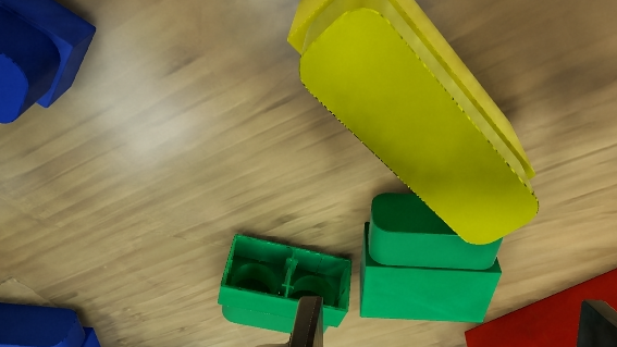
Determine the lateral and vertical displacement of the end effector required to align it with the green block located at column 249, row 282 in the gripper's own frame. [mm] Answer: The sideways and vertical offset from the gripper's axis to the green block located at column 249, row 282 is 94 mm to the left and 25 mm down.
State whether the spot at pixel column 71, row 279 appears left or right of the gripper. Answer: Should be left.
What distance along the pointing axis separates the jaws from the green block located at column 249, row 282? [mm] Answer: Around 86 mm to go.
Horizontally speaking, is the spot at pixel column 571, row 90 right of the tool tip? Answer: yes
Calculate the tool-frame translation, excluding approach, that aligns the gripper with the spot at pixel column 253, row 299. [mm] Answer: The alignment correction needed for the spot at pixel column 253, row 299 in the gripper frame is 83 mm to the left and 19 mm down.
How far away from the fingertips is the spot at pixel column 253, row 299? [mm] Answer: The fingertips are 98 mm from the spot at pixel column 253, row 299.
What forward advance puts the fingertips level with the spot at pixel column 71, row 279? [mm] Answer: Looks like 88 mm.
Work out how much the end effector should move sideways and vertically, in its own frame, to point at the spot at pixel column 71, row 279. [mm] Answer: The sideways and vertical offset from the gripper's axis to the spot at pixel column 71, row 279 is 199 mm to the left and 25 mm down.
